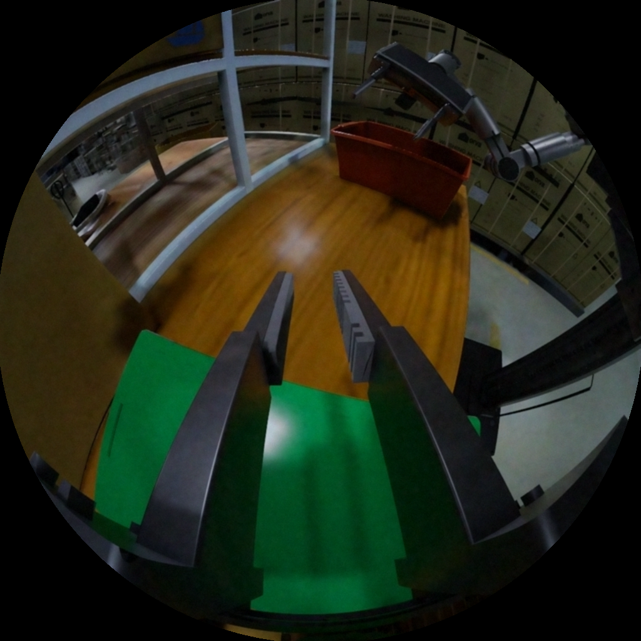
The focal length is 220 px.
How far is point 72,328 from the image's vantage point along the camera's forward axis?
153 millimetres

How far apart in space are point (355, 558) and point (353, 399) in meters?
0.11

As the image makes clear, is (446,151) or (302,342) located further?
(446,151)

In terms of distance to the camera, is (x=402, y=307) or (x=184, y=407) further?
(x=402, y=307)

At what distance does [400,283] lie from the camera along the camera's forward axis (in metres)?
0.34

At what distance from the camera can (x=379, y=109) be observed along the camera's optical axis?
1142 millimetres

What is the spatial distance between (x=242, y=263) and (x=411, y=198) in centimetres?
39.8

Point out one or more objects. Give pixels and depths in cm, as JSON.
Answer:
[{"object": "red plastic bin", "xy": [424, 188], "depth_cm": 39.0}]

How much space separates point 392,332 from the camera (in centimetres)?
4.2

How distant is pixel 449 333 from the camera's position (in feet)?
0.99

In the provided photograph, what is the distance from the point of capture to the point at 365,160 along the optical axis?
413 millimetres

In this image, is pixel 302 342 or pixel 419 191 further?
pixel 419 191

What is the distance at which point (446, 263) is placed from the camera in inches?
14.55

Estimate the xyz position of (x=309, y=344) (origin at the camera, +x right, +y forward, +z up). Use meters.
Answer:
(-0.014, 0.291, -0.032)

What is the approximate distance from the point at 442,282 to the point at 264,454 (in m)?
0.37

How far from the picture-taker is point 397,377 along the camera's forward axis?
0.03 m

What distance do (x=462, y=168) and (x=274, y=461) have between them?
28.42 inches

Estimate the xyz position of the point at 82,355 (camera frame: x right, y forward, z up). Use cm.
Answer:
(-31.7, 17.3, -4.6)
